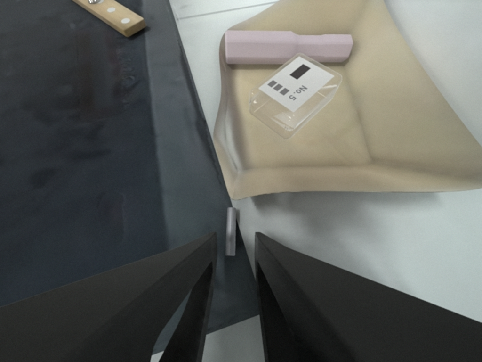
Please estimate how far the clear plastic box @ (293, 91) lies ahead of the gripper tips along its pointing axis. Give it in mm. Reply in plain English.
Projected onto the approach axis, the distance from the fingertips to the clear plastic box @ (293, 91) comes to 48 millimeters.
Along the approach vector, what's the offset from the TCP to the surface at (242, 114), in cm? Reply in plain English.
Along where the gripper points, the separation between its tips and the surface at (242, 114) is 6.9 centimeters.
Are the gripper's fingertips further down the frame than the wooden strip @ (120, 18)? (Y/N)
Y.
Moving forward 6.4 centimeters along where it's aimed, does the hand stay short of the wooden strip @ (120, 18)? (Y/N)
Y.
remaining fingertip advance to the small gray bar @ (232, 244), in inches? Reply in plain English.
The axial distance from the jaws to the small gray bar @ (232, 244) is 0.3 inches.
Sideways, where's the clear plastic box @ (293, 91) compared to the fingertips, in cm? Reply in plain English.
The off-center distance of the clear plastic box @ (293, 91) from the gripper centerline is 3.7 centimeters right.
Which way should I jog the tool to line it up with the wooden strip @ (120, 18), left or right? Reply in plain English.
To line up with the wooden strip @ (120, 18), the gripper must shift left.
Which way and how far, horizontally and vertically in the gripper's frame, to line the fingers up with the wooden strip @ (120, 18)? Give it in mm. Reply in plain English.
Aligning the claw with the wooden strip @ (120, 18) in gripper coordinates takes 113 millimeters left and 162 millimeters up.
